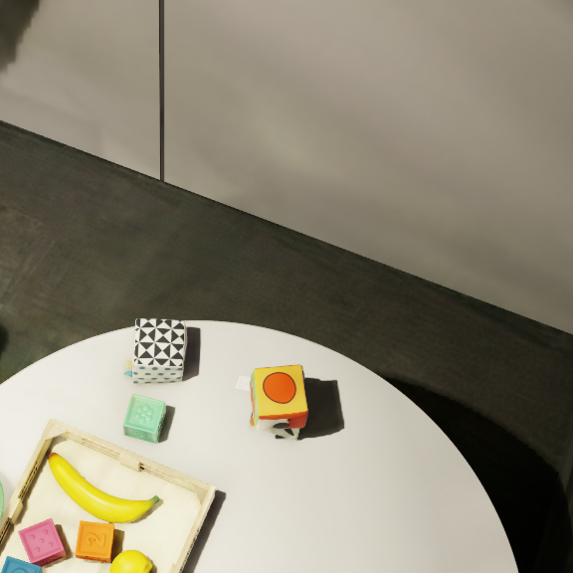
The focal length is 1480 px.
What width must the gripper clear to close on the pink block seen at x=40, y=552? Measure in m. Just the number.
0.05
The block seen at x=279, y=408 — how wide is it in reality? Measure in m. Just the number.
0.09
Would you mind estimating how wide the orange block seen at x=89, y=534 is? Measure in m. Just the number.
0.05
